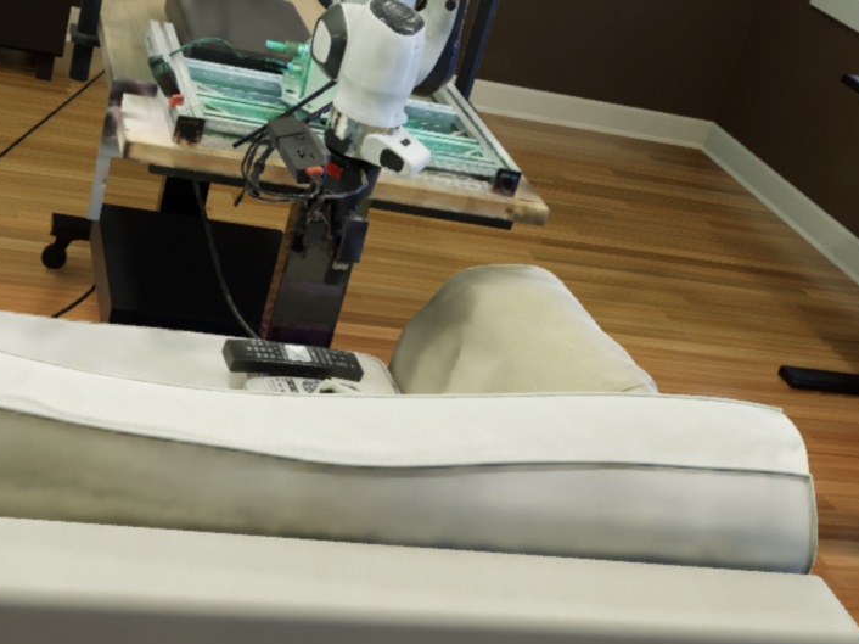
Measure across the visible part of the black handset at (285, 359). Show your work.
Actual size ≈ 19.1 cm
Edge pixels: (222, 354), (359, 365)
Size in the image = √((359 - 222)² + (365 - 354)²) = 137 px
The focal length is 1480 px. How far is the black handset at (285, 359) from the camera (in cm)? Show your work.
Distance from the camera = focal length × actual size / size in the image = 1480 × 19.1 / 137 = 206.3 cm
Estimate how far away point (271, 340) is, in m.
2.161
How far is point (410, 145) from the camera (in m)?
1.779
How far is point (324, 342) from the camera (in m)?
2.182
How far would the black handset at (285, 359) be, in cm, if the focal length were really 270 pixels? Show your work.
Distance from the camera = focal length × actual size / size in the image = 270 × 19.1 / 137 = 37.6 cm
